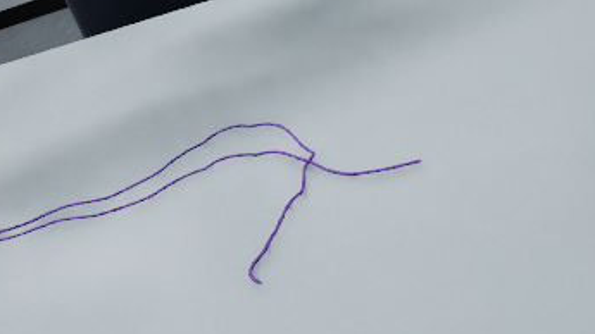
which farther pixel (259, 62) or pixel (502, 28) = Pixel (259, 62).
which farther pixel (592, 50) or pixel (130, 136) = Pixel (130, 136).
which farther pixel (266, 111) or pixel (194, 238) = Pixel (266, 111).
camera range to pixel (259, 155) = 41.2 cm.
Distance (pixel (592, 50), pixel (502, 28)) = 6.7 cm.
